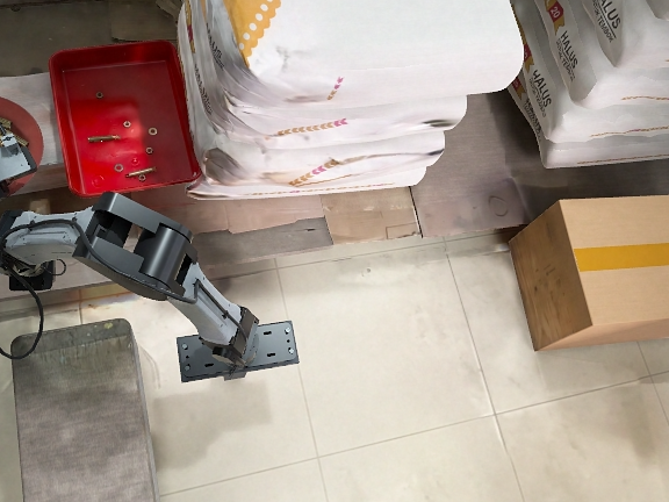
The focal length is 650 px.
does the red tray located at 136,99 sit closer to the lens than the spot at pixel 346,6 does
no
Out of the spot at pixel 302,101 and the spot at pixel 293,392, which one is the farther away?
the spot at pixel 293,392
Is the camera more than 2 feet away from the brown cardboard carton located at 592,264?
yes
